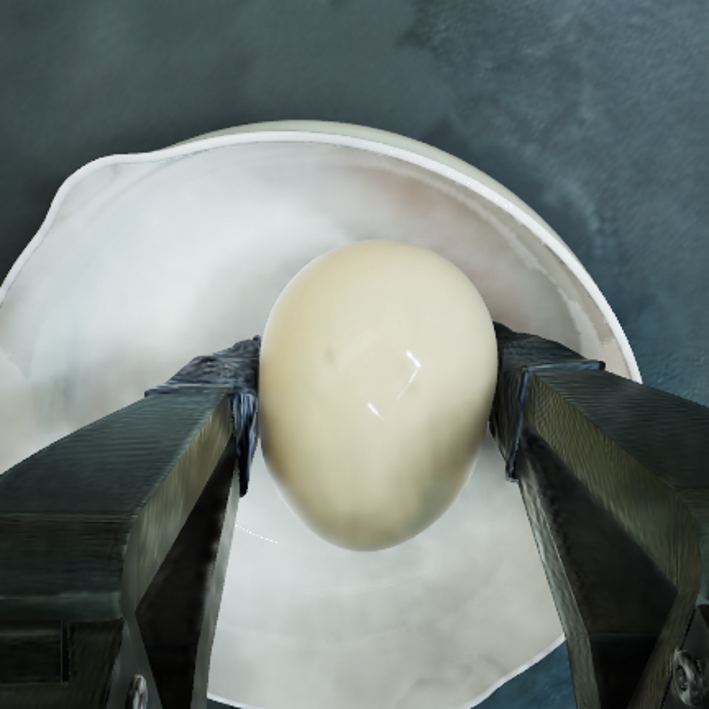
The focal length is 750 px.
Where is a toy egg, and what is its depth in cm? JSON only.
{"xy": [417, 329], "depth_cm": 10.9}
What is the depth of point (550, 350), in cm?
12.6
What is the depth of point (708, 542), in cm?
7.3
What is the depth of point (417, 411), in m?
0.110
